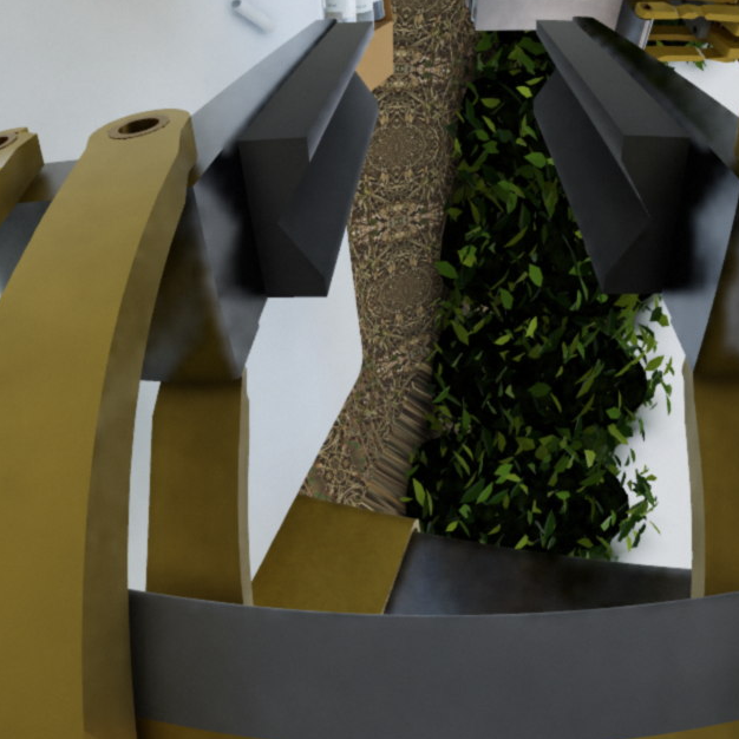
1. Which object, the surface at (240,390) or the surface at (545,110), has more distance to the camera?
The surface at (545,110).
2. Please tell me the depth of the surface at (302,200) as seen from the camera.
75 millimetres.
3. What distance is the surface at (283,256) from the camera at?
71 millimetres.
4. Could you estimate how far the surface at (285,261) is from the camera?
71 millimetres.
